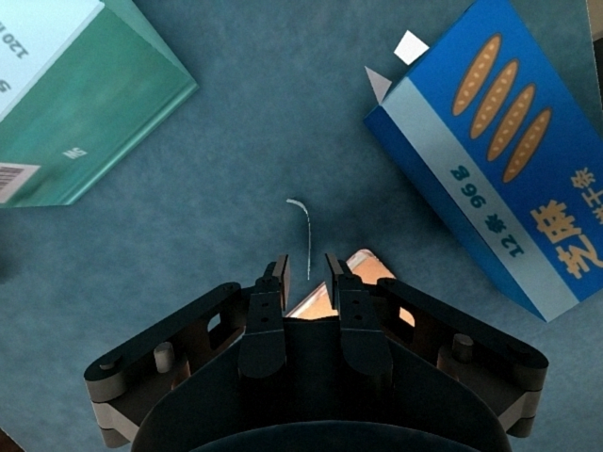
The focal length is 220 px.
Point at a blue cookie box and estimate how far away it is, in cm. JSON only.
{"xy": [473, 95], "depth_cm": 13.7}
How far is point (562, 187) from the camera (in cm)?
14.6
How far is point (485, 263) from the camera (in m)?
0.186
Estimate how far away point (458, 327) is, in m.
0.073
